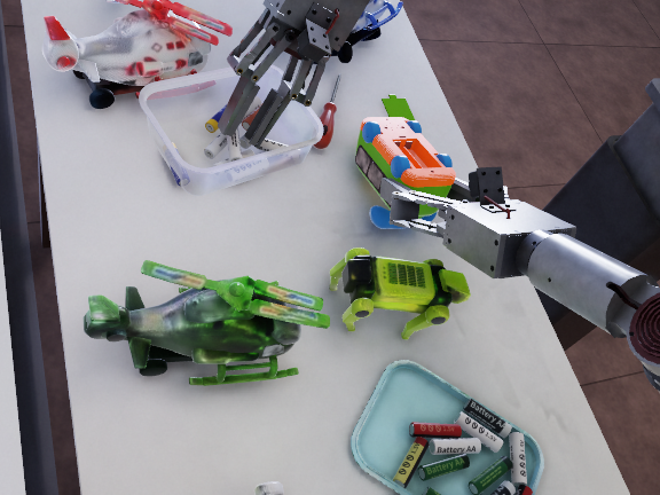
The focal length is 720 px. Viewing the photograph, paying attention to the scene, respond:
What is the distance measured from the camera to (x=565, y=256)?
549 mm

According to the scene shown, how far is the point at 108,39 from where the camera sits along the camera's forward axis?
741 mm

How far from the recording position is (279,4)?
68.7cm

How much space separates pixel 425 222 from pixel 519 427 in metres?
0.23

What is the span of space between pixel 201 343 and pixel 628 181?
2.137 feet

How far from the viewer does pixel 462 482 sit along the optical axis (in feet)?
2.19

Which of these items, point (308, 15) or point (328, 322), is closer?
point (328, 322)

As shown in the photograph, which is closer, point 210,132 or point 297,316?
point 297,316

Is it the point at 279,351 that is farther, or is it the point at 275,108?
the point at 275,108

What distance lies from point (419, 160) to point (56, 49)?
0.39 m

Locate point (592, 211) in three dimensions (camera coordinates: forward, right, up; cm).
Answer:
(102.5, 37.9, 5.2)

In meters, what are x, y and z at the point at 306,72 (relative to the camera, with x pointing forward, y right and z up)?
(0.740, -0.024, 0.180)

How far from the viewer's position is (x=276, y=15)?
687mm

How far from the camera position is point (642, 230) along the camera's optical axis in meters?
0.95

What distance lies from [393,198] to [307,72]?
0.608 ft

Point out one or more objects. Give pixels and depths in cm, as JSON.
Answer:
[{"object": "green toy helicopter", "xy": [260, 319], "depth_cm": 60.1}, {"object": "black battery", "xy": [503, 429], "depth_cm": 69.6}, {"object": "white battery", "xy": [520, 478], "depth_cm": 67.2}, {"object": "lime green robot dog", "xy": [368, 292], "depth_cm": 66.5}]

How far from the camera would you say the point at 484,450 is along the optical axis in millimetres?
693

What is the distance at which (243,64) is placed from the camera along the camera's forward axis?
70.7 cm
